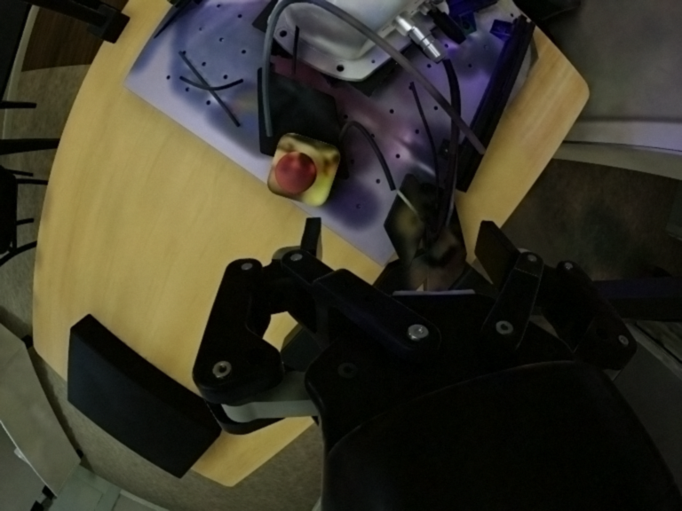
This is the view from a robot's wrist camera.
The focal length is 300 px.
Prompt: Has the stop button at 295,179 got more than 59 cm of space between it and the camera?
1: No 2: Yes
Response: 1

Prompt: For this image, is point 480,250 less than 23 cm away from the camera?
1: Yes 2: No
Response: 1

Prompt: How far away from the viewer does point 496,43 sit?
1: 87 cm 2: 51 cm 3: 30 cm 4: 148 cm
Response: 3

Prompt: Depth estimate for point 310,184, please.
1: 28 cm 2: 48 cm
Response: 1

